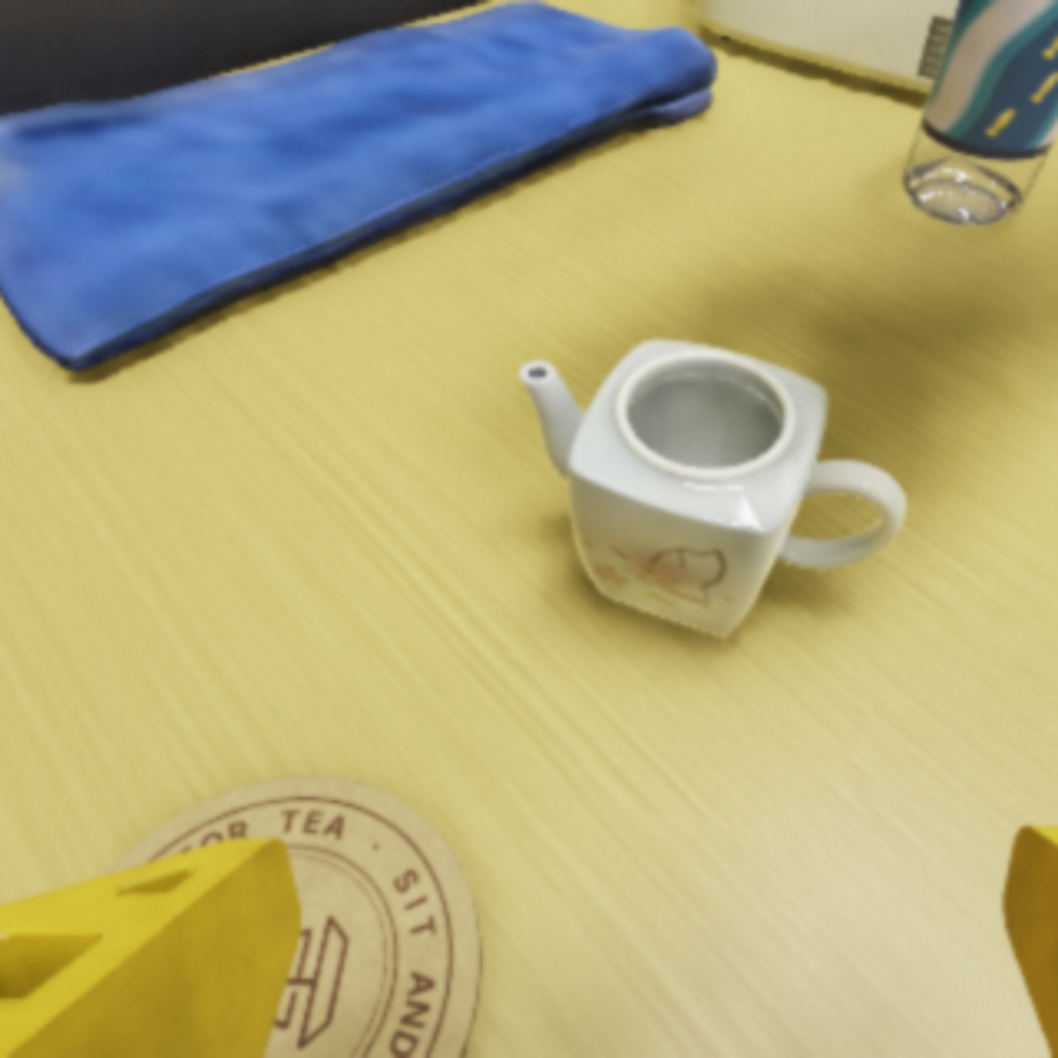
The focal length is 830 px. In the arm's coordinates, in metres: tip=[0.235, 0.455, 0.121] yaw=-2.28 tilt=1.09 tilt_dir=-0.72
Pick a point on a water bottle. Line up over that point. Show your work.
Water bottle: pixel (996, 153)
Spot straight below the gripper: (631, 1046)
Gap right in the picture ≈ 0.168 m
Gap up in the picture ≈ 0.340 m
Picture right, in the arm's axes = (cos(yaw), sin(yaw)) = (cos(-2.28), sin(-2.28)) = (-0.651, -0.759)
Picture up, in the arm's axes = (-sin(yaw), cos(yaw)) = (0.759, -0.651)
Move = gap right × picture right + gap up × picture up = 0.168 × (-0.651, -0.759) + 0.340 × (0.759, -0.651) = (0.149, -0.349) m
Target = tip + move = (0.235, 0.455) + (0.149, -0.349) = (0.384, 0.106) m
Distance to move = √(0.149² + (-0.349)²) = 0.379 m
Lined up before the move (within 0.02 m)? 0.379 ≥ 0.02, so no
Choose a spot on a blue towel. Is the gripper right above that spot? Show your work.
Blue towel: pixel (81, 226)
Spot straight below the gripper: (631, 1046)
Gap right in the picture ≈ -0.233 m
Gap up in the picture ≈ 0.298 m
Picture right, in the arm's axes = (cos(yaw), sin(yaw)) = (cos(-2.28), sin(-2.28)) = (-0.651, -0.759)
Picture up, in the arm's axes = (-sin(yaw), cos(yaw)) = (0.759, -0.651)
Move = gap right × picture right + gap up × picture up = -0.233 × (-0.651, -0.759) + 0.298 × (0.759, -0.651) = (0.378, -0.017) m
Target = tip + move = (0.235, 0.455) + (0.378, -0.017) = (0.613, 0.438) m
Distance to move = √(0.378² + (-0.017)²) = 0.378 m
Lined up (within 0.02 m)? 0.378 ≥ 0.02, so no
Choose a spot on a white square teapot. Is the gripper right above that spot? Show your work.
White square teapot: pixel (652, 457)
Spot straight below the gripper: (631, 1046)
Gap right in the picture ≈ 0.005 m
Gap up in the picture ≈ 0.112 m
Picture right, in the arm's axes = (cos(yaw), sin(yaw)) = (cos(-2.28), sin(-2.28)) = (-0.651, -0.759)
Picture up, in the arm's axes = (-sin(yaw), cos(yaw)) = (0.759, -0.651)
Move = gap right × picture right + gap up × picture up = 0.005 × (-0.651, -0.759) + 0.112 × (0.759, -0.651) = (0.082, -0.077) m
Target = tip + move = (0.235, 0.455) + (0.082, -0.077) = (0.317, 0.378) m
Distance to move = √(0.082² + (-0.077)²) = 0.112 m
Lined up (within 0.02 m)? 0.112 ≥ 0.02, so no
